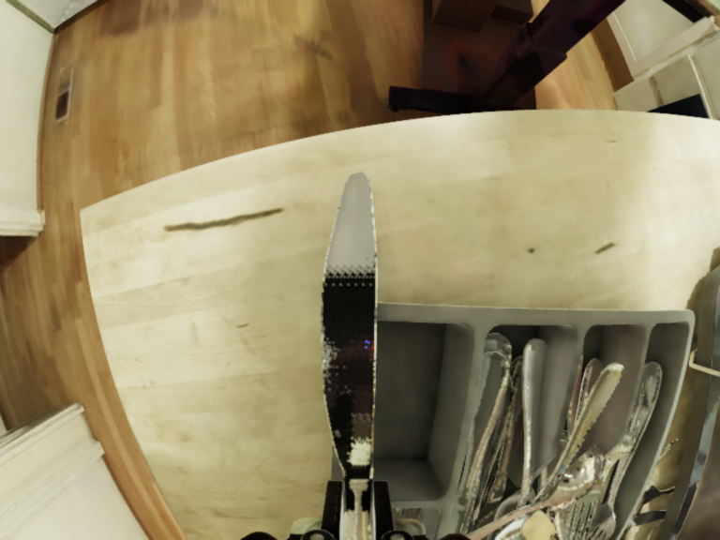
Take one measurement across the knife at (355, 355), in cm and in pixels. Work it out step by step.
True span ≈ 2.2 cm
Endpoints: (321, 355), (375, 356)
Apparent span = √((375 - 321)² + (356 - 355)²) = 54 px
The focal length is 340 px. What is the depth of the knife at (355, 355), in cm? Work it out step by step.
Distance from the camera = focal length × true span / apparent span = 340 × 2.2 / 54 = 13.9 cm
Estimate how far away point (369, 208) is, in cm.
13.2
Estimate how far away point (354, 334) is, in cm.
13.3
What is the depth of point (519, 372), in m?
0.190
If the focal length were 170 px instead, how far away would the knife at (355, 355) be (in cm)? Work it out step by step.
Distance from the camera = focal length × true span / apparent span = 170 × 2.2 / 54 = 6.9 cm
